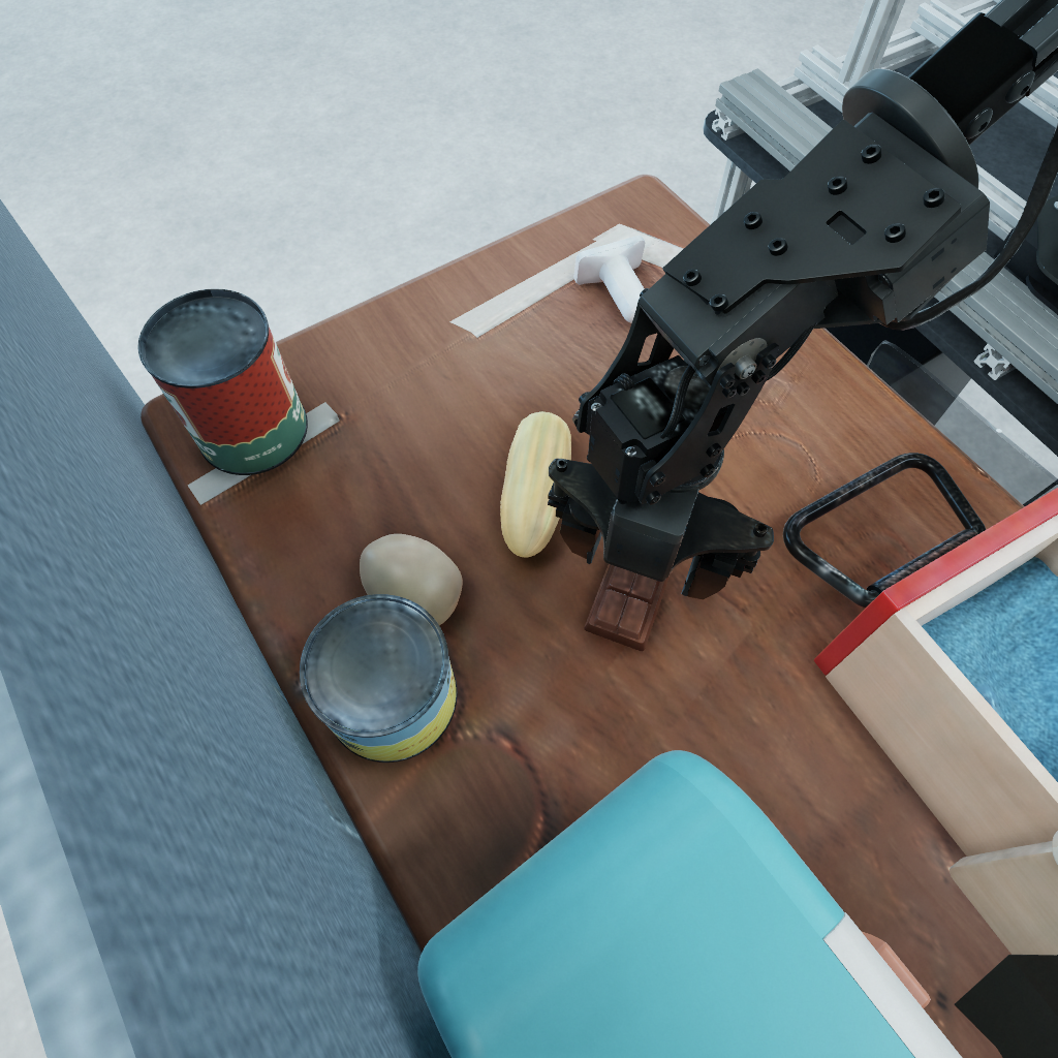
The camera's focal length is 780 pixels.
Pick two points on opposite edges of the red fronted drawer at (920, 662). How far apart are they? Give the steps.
Real span ≈ 17.3 cm
Opposite edges: (920, 453), (920, 796)
Span in pixels = 796 - 453 = 343 px
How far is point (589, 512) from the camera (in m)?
0.341
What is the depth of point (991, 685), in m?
0.350
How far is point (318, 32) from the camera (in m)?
1.815
